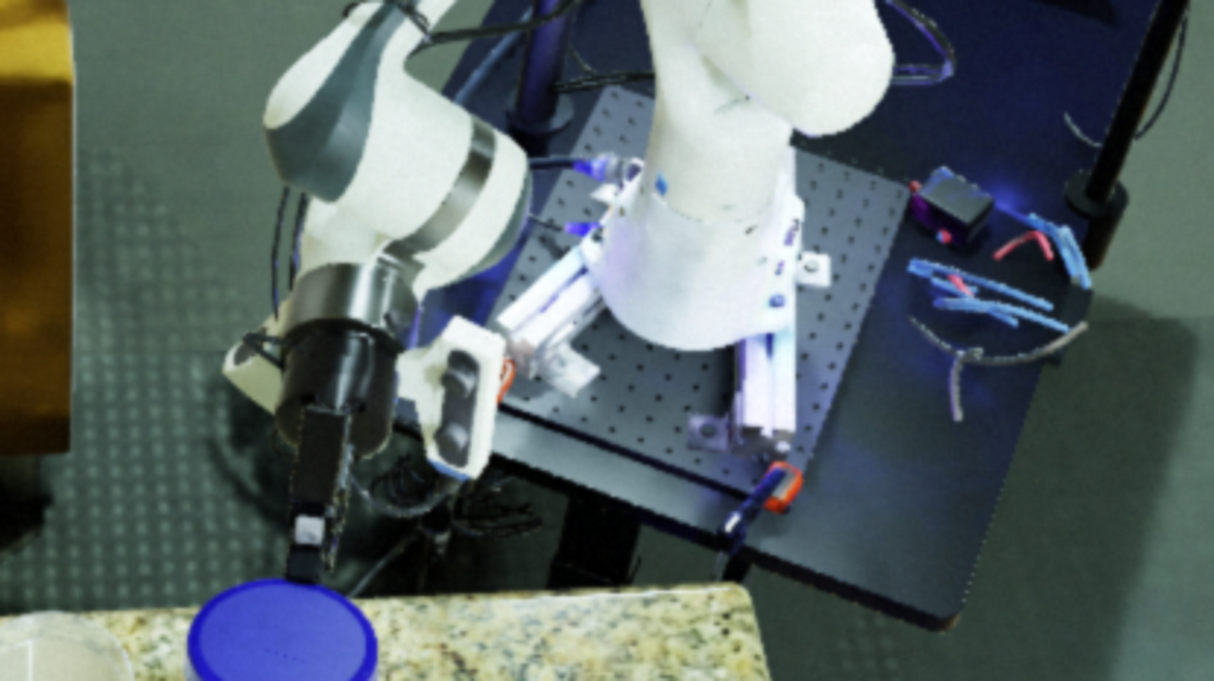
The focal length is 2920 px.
1. Give me the width of the small black box at <931, 200>, please. Don't use digits.
Seven centimetres.
2. what depth is the small black box at <931, 200> at
Don't use digits.
Two hundred sixty-five centimetres.
